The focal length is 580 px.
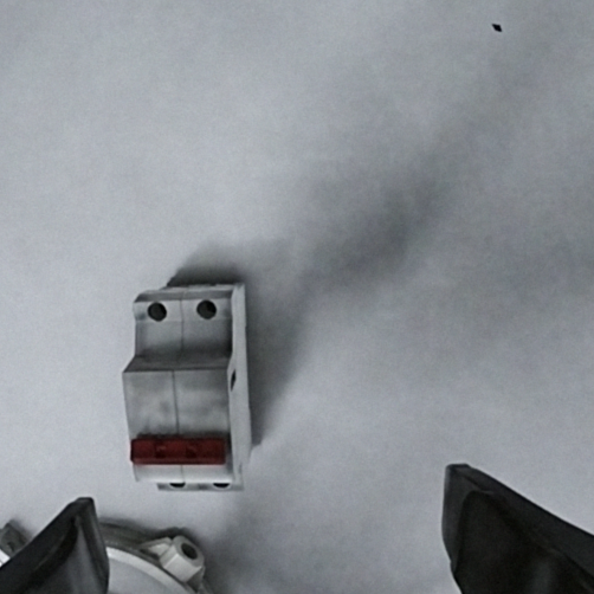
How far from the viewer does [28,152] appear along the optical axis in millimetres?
228

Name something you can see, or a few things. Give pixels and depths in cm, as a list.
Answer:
- white circuit breaker (210, 449): 17.1 cm

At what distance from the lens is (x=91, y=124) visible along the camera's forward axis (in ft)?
0.742

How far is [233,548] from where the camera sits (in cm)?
25.2

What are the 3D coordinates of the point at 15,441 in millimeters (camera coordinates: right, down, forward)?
(-134, 65, 246)

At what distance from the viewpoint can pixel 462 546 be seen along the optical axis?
10.6 centimetres

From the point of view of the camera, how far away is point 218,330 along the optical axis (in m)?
0.191

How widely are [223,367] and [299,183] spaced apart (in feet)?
0.293

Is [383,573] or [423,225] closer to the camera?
[423,225]

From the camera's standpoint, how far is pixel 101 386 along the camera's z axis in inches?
9.51

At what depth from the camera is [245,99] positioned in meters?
0.225

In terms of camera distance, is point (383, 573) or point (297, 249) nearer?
point (297, 249)

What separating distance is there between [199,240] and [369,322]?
7.7 centimetres

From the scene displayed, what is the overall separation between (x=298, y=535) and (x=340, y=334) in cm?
9.7

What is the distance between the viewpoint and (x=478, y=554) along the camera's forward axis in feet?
0.320

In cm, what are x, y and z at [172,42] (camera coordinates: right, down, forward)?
(-5.0, -10.8, 22.2)

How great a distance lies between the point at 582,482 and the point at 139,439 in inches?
8.21
